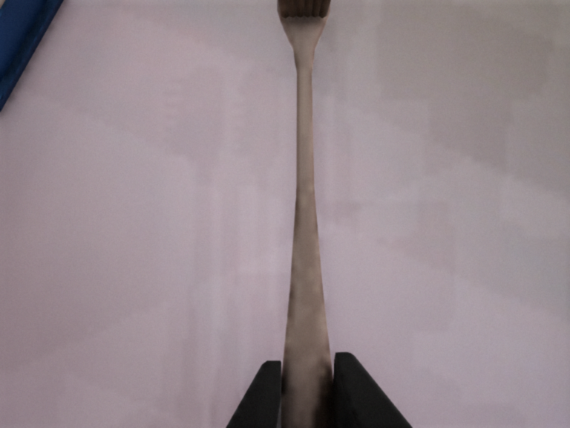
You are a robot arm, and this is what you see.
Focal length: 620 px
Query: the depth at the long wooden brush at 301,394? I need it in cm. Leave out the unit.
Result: 11.2
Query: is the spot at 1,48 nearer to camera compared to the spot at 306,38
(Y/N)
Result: N
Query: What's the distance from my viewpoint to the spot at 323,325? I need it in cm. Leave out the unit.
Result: 11.5
